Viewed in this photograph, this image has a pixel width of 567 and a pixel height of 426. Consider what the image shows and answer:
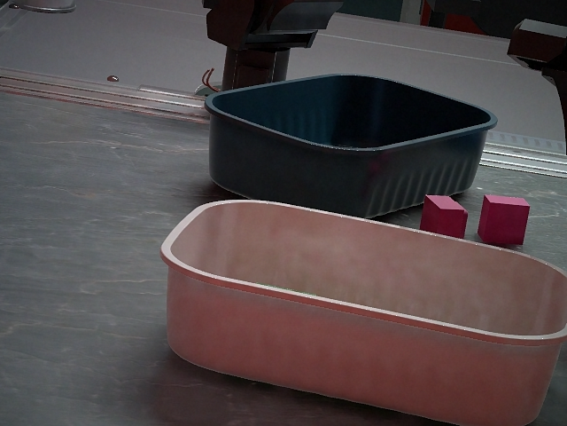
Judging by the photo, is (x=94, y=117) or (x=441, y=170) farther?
(x=94, y=117)

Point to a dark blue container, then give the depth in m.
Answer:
(428,139), 1.350 m

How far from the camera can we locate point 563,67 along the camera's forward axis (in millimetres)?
1211

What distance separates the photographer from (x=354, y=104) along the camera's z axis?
5.018ft

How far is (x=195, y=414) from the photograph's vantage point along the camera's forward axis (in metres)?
0.98

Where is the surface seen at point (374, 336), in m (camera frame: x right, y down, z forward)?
(0.051, 0.069, 0.986)

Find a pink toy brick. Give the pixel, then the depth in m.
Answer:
(496, 217), 1.343 m

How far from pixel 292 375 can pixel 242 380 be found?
0.04 metres

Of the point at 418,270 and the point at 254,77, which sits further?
the point at 254,77

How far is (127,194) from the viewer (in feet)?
4.37

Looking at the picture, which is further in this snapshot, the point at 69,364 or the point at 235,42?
the point at 235,42

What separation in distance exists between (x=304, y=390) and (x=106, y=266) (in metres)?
0.22

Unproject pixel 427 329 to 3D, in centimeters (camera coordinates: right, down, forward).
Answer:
(8.0, 6.4, 97.8)

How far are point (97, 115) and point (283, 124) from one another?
0.568ft

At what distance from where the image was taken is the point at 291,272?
1143 millimetres

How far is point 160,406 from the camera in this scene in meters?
0.98

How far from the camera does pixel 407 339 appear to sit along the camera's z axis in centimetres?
98.2

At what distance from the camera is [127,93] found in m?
1.62

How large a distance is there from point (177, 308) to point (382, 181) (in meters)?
0.35
